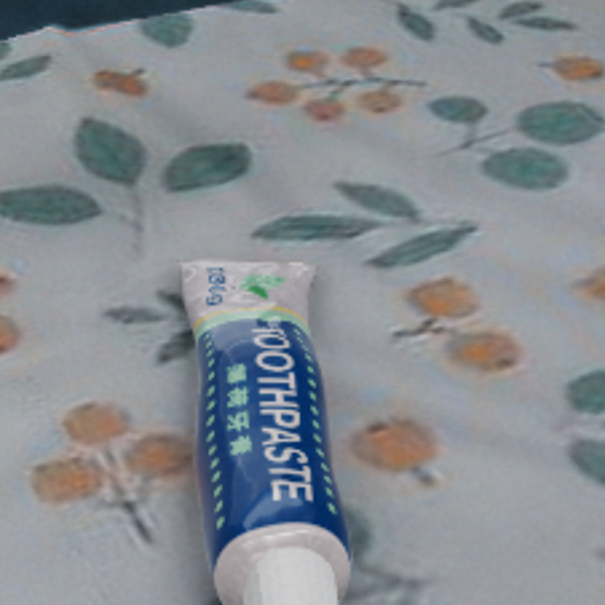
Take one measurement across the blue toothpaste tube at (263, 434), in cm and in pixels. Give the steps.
Actual size ≈ 3.8 cm
Opposite edges: (195, 443), (329, 427)
Size in the image = √((329 - 195)² + (443 - 427)²) = 135 px
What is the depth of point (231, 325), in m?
0.532
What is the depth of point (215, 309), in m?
0.550
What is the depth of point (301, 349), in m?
0.516
